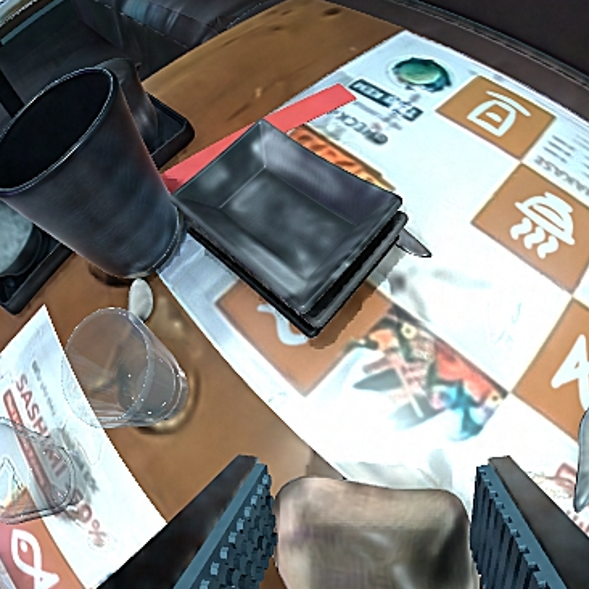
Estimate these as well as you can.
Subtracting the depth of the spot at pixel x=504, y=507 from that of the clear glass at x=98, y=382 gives 12.8 cm.
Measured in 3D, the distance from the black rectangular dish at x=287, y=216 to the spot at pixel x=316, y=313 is 5.4 cm.
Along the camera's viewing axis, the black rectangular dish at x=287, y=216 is 19.0 cm out.
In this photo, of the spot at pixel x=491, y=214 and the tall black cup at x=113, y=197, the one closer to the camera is the tall black cup at x=113, y=197.
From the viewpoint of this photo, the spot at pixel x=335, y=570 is 7.0 cm away.
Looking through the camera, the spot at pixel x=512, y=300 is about 18.4 cm away.
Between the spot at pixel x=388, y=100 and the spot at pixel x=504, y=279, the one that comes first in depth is the spot at pixel x=504, y=279.
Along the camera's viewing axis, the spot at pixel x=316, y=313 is 16.5 cm out.
